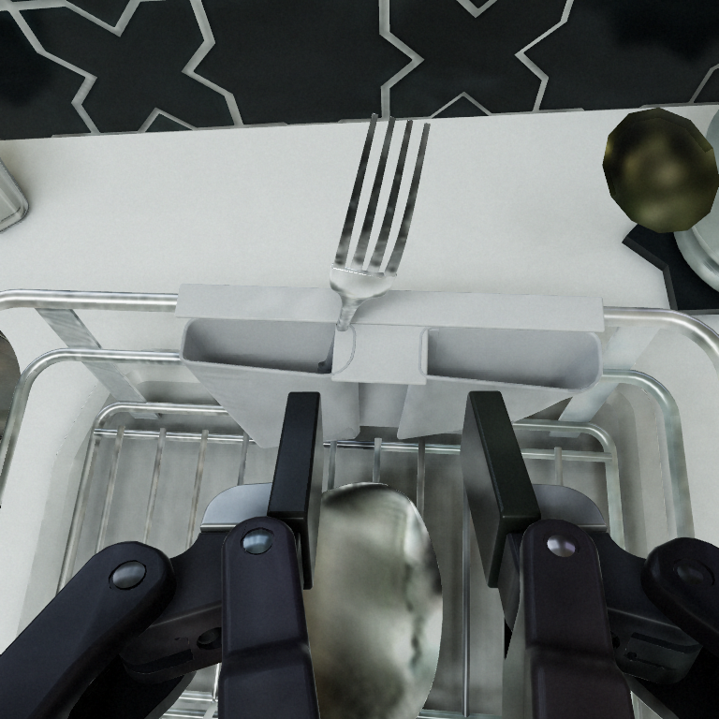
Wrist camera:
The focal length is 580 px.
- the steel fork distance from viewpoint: 19 centimeters
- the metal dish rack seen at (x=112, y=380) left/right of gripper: Left
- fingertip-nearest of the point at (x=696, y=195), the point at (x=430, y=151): The point at (x=696, y=195)
